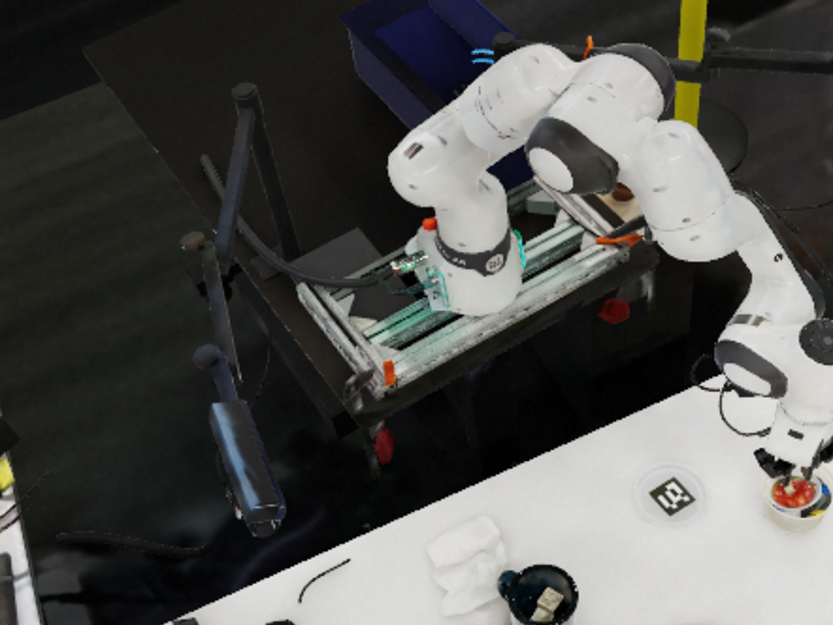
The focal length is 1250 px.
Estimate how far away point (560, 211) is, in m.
2.194
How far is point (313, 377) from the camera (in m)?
2.762
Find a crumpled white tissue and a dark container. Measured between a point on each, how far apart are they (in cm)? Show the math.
Crumpled white tissue: at (472, 575), depth ≈ 195.9 cm
Dark container: at (511, 586), depth ≈ 185.1 cm
Gap across the image ≈ 5.1 cm
Depth gap = 195.9 - 185.1 = 10.8 cm
Total distance = sqrt(gap across the image^2 + depth gap^2) = sqrt(5.1^2 + 10.8^2) = 11.9 cm
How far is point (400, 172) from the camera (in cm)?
178.6
